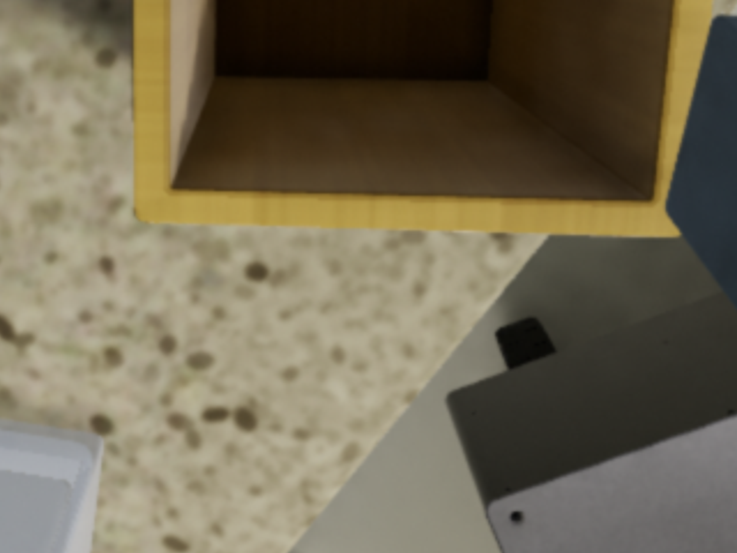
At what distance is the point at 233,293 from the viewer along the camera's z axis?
0.317 meters

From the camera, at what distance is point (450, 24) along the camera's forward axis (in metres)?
0.288

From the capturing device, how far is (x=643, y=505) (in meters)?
0.863

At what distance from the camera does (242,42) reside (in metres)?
0.284

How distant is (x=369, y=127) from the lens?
22.1 cm

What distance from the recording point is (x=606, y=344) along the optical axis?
101.0 centimetres

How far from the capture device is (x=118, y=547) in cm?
34.1

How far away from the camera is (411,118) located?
0.767 ft
